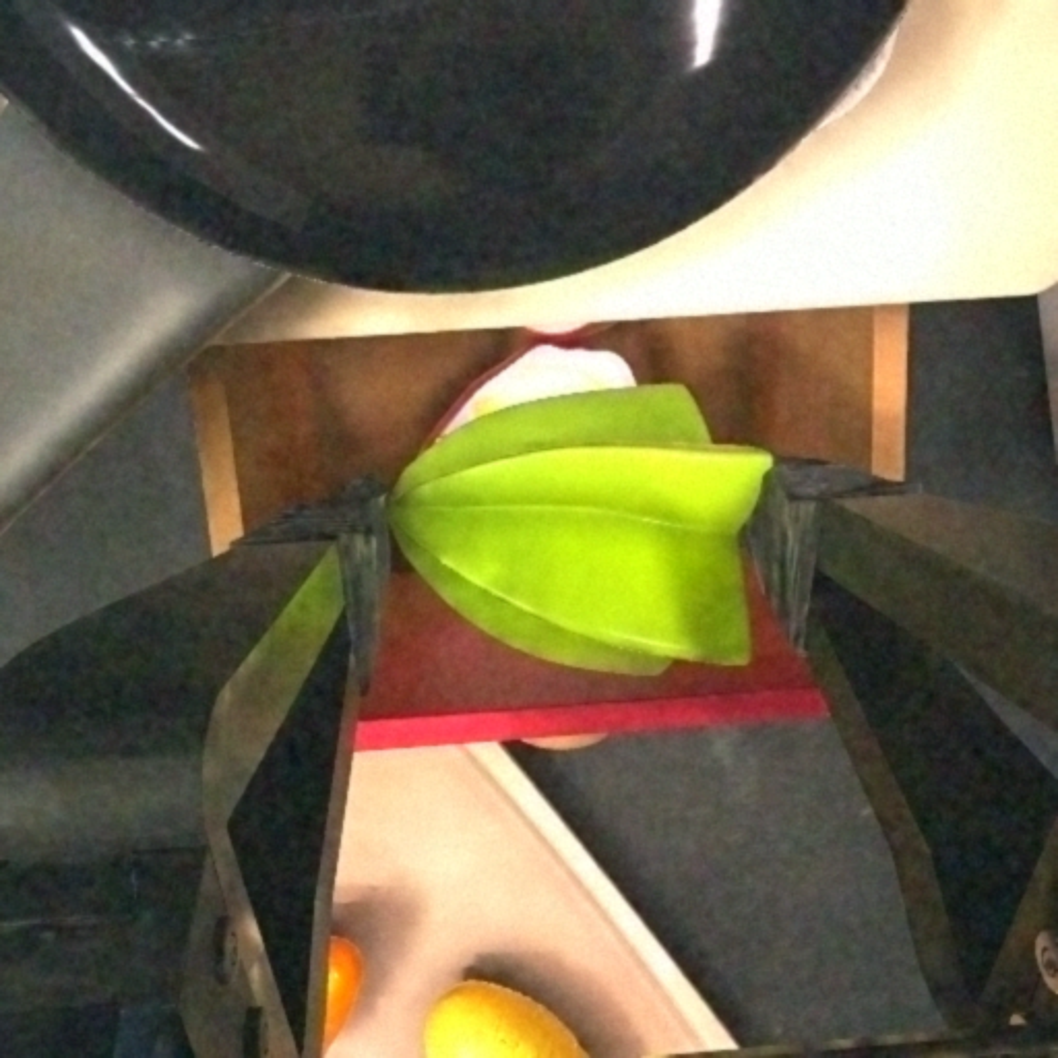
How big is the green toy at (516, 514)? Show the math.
Physical span ≈ 4.8 cm
Endpoints: (388, 500), (737, 538)
Apparent span = √((737 - 388)² + (538 - 500)²) = 351 px
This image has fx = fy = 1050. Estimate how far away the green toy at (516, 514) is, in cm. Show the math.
Distance from the camera = focal length · physical span / apparent span = 1050 · 4.8 / 351 = 14.4 cm
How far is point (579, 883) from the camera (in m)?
0.283
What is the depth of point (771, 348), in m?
0.222
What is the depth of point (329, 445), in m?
0.245
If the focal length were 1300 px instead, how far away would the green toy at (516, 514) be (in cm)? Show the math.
Distance from the camera = focal length · physical span / apparent span = 1300 · 4.8 / 351 = 17.8 cm
